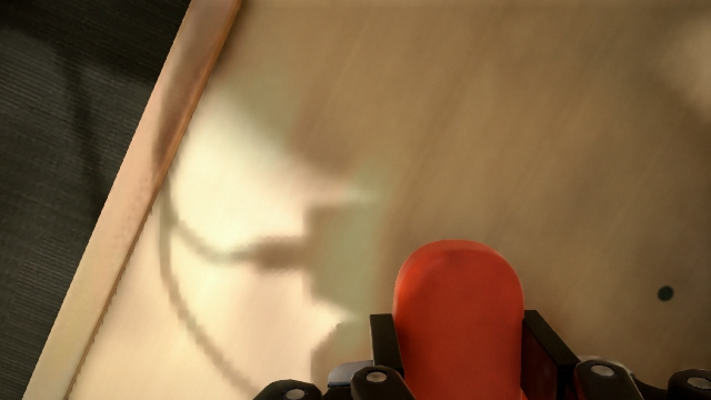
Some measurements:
Depth estimate for the surface at (253, 58), please.
[A] 8 centimetres
[B] 23 centimetres
[C] 5 centimetres
[D] 14 centimetres
[B] 23 centimetres
Depth estimate for the surface at (143, 225), please.
[A] 13 centimetres
[B] 45 centimetres
[C] 24 centimetres
[C] 24 centimetres
Depth estimate for the surface at (486, 157), please.
[A] 48 centimetres
[B] 12 centimetres
[C] 24 centimetres
[D] 6 centimetres
[C] 24 centimetres
Depth estimate for the surface at (363, 18), please.
[A] 33 centimetres
[B] 22 centimetres
[B] 22 centimetres
Depth estimate for the surface at (517, 159), please.
[A] 3 centimetres
[B] 5 centimetres
[C] 11 centimetres
[D] 24 centimetres
[D] 24 centimetres
Depth estimate for the surface at (528, 261), please.
[A] 50 centimetres
[B] 25 centimetres
[C] 12 centimetres
[D] 101 centimetres
[B] 25 centimetres
How far away does the surface at (9, 382) sit from the point where this was shot?
[A] 99 centimetres
[B] 206 centimetres
[C] 23 centimetres
[D] 47 centimetres
[A] 99 centimetres
